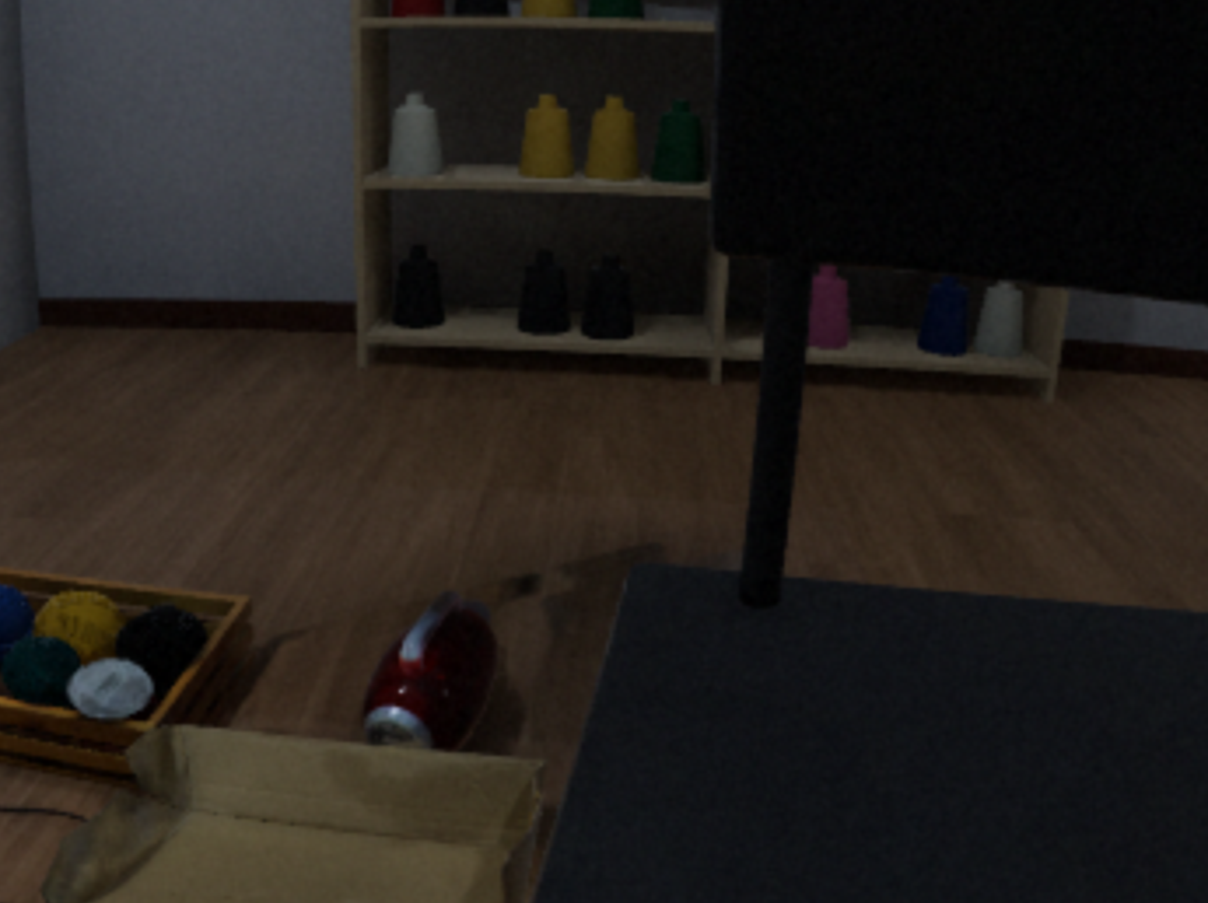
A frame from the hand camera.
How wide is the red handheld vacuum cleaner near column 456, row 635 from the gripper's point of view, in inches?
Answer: 4.7 in.
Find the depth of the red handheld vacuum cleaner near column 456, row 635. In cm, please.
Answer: 118.4 cm.
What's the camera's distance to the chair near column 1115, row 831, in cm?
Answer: 36.1 cm.
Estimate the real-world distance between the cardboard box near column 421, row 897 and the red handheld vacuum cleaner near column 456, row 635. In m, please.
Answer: 0.334 m.
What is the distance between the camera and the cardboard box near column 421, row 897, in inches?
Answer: 35.8 in.
